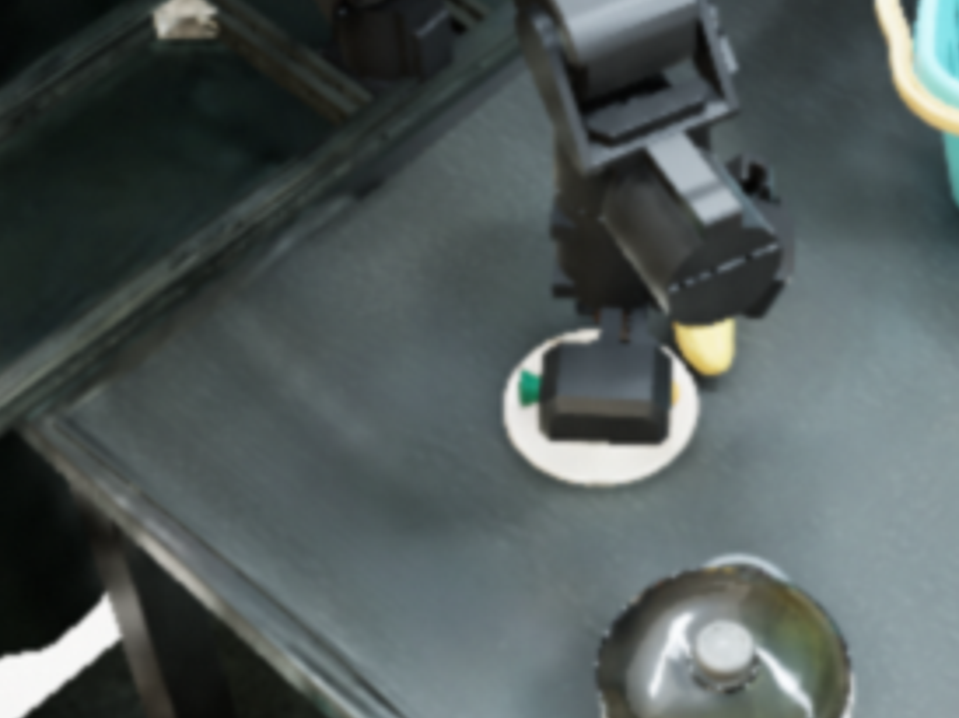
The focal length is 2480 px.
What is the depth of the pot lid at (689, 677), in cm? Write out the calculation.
True span ≈ 11.5 cm
Edge pixels: (595, 677), (850, 677)
Span in pixels = 850 - 595 = 255 px
Distance from the camera = focal length * true span / span in pixels = 2480 * 11.5 / 255 = 111.8 cm
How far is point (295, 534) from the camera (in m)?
1.25
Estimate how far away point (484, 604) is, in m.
1.22
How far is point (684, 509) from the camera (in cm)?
124.8
